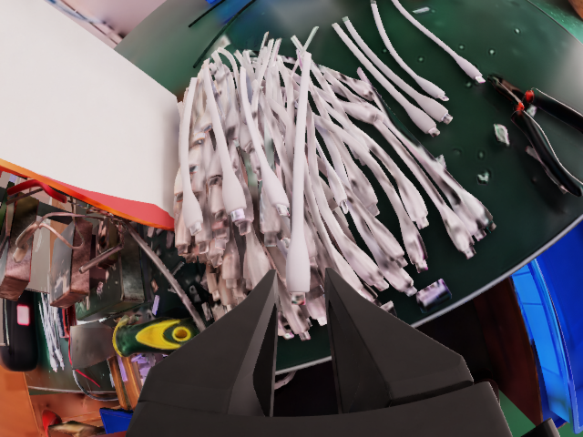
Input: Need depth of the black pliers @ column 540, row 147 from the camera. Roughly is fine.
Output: 5 inches
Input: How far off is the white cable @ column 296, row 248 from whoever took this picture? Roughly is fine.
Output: 6 inches
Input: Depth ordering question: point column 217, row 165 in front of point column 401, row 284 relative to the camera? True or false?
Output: false
